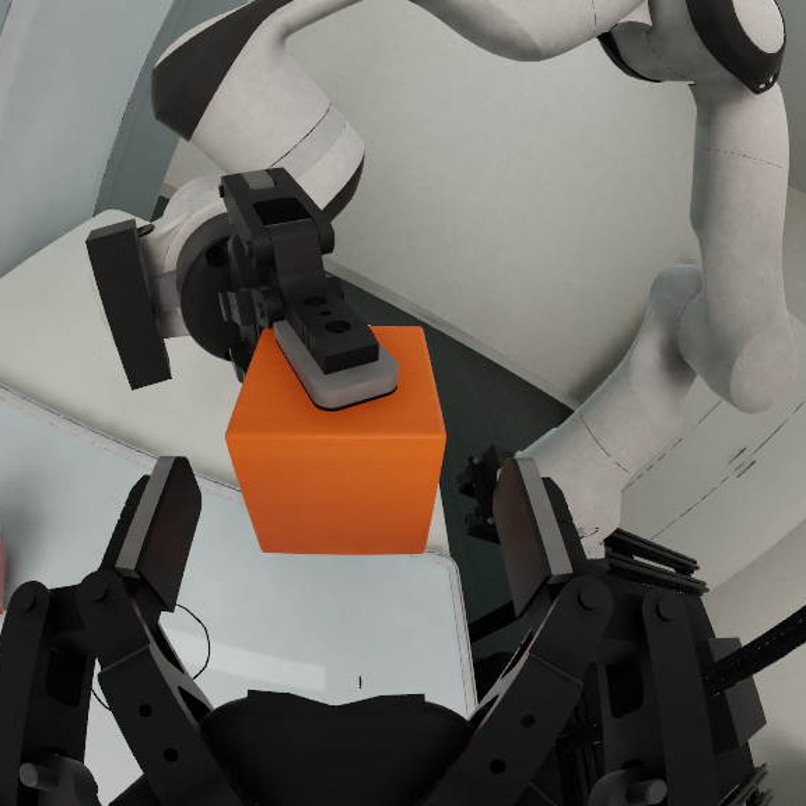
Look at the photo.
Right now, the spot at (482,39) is 12.9 in from the gripper tips.
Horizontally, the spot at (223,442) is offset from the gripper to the left.
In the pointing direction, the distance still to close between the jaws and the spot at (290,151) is 8.7 in.
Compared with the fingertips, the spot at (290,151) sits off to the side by 1.7 in left.
